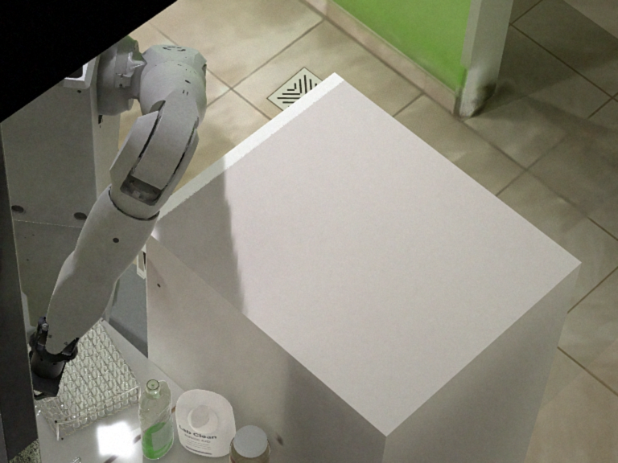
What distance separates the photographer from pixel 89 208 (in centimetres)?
361.7

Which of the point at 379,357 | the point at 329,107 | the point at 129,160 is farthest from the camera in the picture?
the point at 329,107

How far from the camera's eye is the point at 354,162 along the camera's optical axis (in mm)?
3587

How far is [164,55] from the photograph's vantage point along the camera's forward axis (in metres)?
3.412

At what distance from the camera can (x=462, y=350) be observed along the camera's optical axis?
335.5 cm

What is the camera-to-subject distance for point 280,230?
11.439 ft

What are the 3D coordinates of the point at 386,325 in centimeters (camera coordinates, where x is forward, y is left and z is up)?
(337.8, -13.6, -16.4)

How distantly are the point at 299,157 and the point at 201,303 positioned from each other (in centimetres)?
33.9

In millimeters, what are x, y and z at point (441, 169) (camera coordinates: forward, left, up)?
(3589, -246, 116)

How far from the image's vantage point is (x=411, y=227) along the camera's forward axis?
11.504 ft

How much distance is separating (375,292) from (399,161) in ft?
0.983

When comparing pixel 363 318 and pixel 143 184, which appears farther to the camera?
pixel 363 318

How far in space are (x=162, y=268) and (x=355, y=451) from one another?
0.490 metres

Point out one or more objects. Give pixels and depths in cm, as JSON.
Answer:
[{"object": "clear bottle", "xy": [155, 417], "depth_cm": 354.5}, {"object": "clear rack", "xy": [98, 375], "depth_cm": 370.9}]

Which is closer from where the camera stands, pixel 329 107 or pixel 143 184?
pixel 143 184

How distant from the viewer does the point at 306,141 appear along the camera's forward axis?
11.846 feet

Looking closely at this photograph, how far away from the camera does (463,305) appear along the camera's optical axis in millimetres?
3410

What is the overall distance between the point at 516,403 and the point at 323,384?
57.7 centimetres
